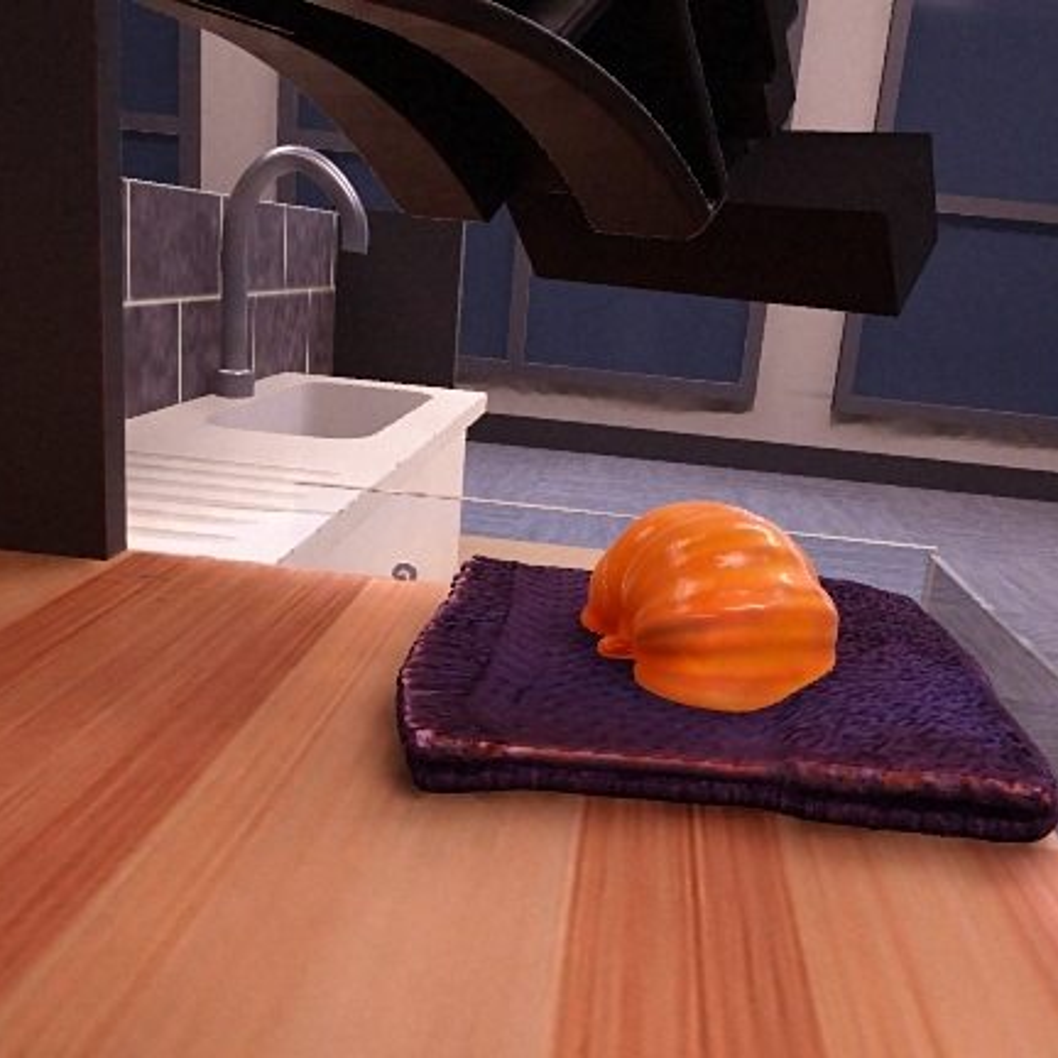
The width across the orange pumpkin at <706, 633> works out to 1.8 in.
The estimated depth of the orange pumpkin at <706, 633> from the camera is 7.3 in.
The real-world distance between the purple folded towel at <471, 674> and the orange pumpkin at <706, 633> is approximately 1.7 in.
